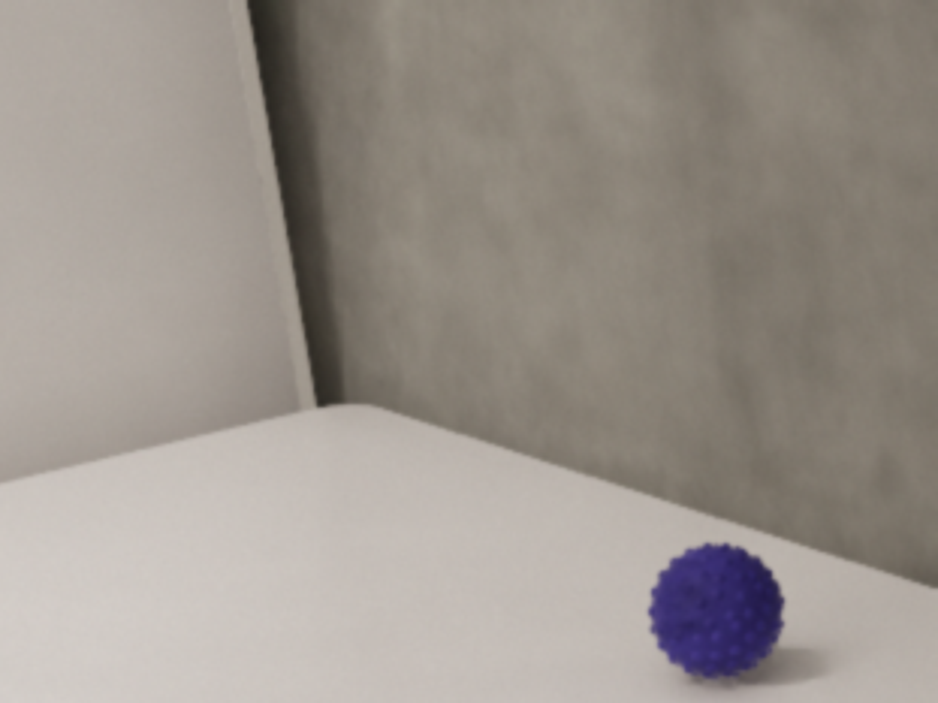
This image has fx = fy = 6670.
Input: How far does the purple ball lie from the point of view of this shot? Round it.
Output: 4.3 m
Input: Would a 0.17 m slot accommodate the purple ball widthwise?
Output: yes
